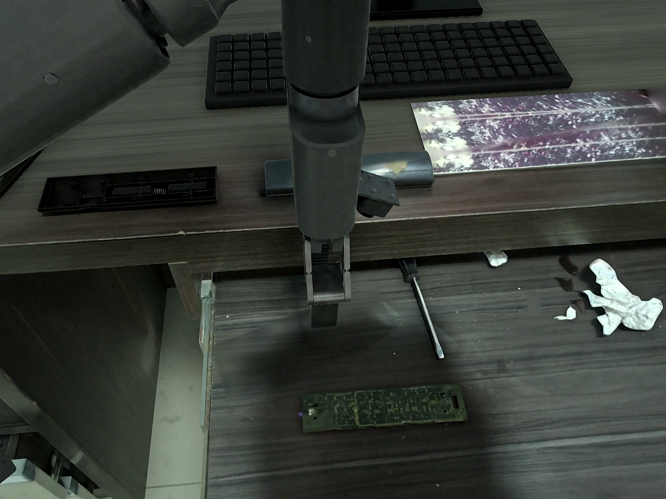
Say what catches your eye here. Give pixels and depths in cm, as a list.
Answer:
- black handled screwdriver (412, 271): 61.4 cm
- green circuit board (409, 400): 53.0 cm
- keyboard (477, 65): 67.2 cm
- purple desk mat (589, 129): 62.3 cm
- large white crumpled tissue (636, 318): 58.1 cm
- black remote back cover (96, 191): 55.2 cm

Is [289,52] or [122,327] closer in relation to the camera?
[289,52]

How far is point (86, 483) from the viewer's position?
1.088 meters

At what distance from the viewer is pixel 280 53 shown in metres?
0.681

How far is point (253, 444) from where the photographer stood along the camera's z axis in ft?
1.675

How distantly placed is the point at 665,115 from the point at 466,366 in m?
0.379

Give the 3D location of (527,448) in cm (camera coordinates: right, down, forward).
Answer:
(17.9, 18.3, 50.9)

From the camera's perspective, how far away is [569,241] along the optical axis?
23.42 inches

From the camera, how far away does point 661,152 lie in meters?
0.598

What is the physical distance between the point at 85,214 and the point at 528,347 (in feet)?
1.538

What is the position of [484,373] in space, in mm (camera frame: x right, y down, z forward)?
(153, 125, 556)

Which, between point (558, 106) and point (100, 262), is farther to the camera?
point (558, 106)

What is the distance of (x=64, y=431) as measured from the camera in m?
0.843

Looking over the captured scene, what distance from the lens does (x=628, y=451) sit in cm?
50.8

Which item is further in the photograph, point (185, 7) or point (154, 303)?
point (154, 303)

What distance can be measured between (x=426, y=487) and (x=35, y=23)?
45.4 cm

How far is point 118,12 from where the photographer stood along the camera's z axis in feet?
0.622

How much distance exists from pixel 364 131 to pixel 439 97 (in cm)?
37.5
